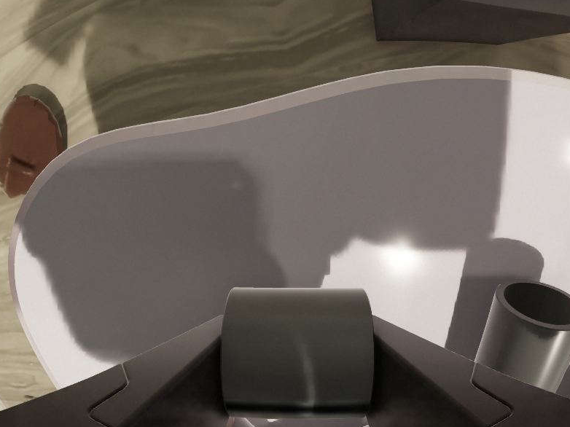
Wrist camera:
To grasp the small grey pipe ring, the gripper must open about 28mm.
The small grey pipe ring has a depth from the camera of 66mm.
